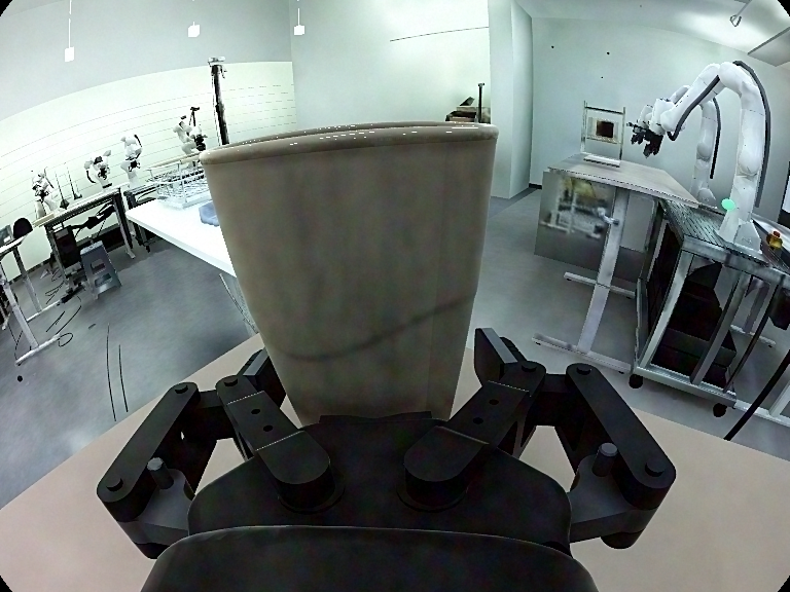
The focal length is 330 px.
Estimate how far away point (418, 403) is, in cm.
10.2
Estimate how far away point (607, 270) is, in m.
1.25
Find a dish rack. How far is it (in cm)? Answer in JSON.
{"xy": [189, 198], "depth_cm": 92.5}
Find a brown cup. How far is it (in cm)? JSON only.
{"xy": [380, 225], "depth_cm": 6.5}
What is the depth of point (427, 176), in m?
0.06
